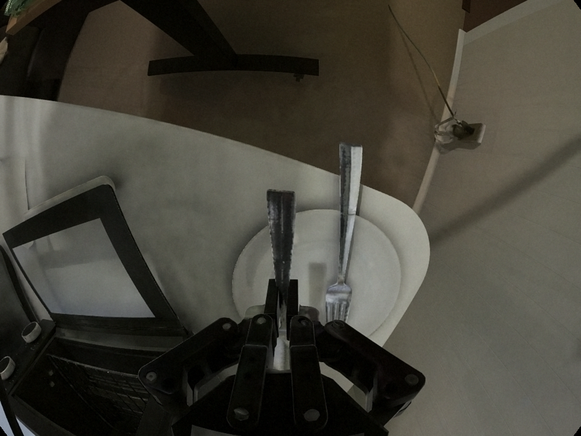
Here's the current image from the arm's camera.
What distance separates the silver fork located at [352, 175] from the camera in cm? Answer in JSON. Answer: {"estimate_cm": 19.8}
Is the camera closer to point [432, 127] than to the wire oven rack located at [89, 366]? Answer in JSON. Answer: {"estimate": false}
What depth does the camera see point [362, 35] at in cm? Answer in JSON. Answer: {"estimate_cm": 78.9}
